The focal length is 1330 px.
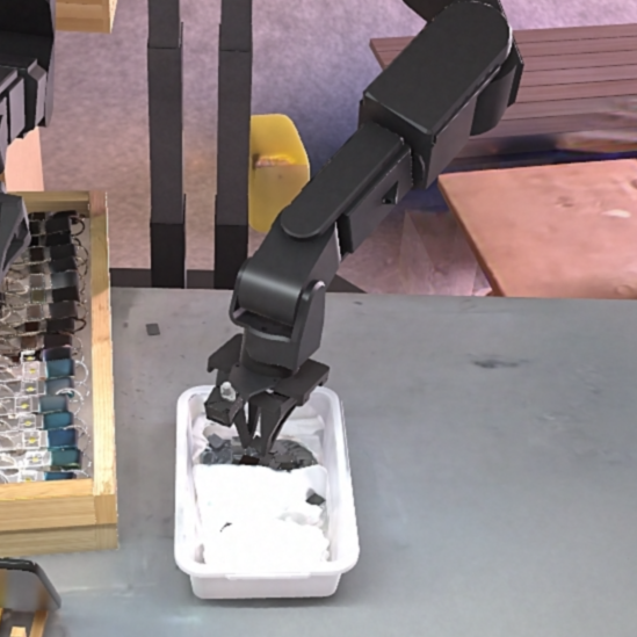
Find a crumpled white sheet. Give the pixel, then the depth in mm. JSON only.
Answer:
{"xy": [255, 502], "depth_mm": 1296}

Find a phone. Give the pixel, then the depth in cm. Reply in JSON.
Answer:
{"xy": [16, 578], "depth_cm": 106.4}

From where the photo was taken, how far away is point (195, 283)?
2410 millimetres

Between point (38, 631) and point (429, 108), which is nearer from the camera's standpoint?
point (38, 631)

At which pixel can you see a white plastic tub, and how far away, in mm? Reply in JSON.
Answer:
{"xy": [283, 578], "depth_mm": 1168}

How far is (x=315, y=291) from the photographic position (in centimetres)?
120.0

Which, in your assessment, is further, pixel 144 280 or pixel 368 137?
pixel 144 280

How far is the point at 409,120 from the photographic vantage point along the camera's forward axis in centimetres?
124.4

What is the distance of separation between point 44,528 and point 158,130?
2.559 feet

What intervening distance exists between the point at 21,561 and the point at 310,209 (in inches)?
16.10

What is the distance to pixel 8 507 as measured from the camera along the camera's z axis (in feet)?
3.902

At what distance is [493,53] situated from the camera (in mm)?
1282

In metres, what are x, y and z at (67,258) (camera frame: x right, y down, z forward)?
(-0.275, -0.066, 1.473)

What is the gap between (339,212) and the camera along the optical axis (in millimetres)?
1223

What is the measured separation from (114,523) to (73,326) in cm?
25.3

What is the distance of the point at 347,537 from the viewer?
1200mm

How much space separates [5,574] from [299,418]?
39.5 centimetres

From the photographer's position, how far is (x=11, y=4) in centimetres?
162.9

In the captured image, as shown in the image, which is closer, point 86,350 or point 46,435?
point 46,435

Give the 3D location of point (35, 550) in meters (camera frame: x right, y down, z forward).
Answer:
(-0.262, 0.215, 1.235)
